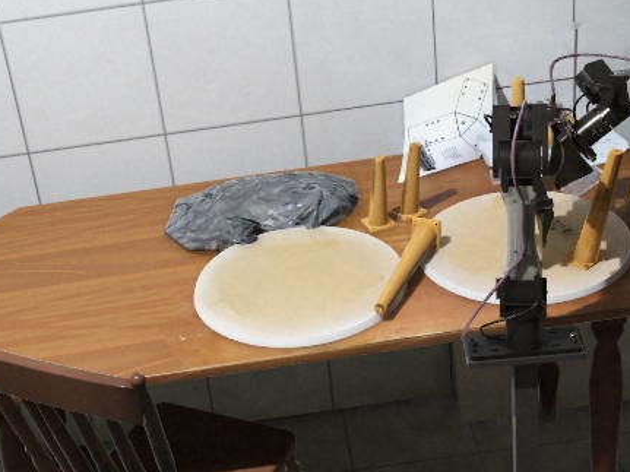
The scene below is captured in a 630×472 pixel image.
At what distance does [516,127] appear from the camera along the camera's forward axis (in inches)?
83.14

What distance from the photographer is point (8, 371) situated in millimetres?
2225

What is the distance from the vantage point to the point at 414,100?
9.942 ft

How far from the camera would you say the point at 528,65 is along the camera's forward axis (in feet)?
9.954

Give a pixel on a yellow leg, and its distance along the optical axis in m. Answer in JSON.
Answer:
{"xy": [410, 198], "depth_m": 2.779}

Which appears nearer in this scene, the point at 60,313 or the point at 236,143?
the point at 60,313

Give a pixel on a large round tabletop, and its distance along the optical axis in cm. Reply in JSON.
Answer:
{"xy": [339, 303], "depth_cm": 251.2}

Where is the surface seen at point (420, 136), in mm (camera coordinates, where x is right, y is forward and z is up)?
(248, 3051, 235)

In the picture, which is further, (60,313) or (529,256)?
(60,313)

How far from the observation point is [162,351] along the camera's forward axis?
2458 millimetres

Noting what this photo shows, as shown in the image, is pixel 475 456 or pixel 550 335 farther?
pixel 475 456

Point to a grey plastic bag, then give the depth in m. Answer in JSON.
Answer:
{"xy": [297, 198], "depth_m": 2.823}

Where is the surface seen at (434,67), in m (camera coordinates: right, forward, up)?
(0.278, 3.011, 0.391)

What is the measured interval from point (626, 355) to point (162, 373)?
1443 mm

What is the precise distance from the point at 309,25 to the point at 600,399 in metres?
1.045

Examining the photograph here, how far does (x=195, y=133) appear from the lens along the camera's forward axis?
302.3 centimetres

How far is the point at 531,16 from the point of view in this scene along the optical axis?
2975mm

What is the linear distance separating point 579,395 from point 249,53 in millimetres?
1260

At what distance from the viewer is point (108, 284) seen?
269.1cm

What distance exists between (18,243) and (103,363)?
0.562m
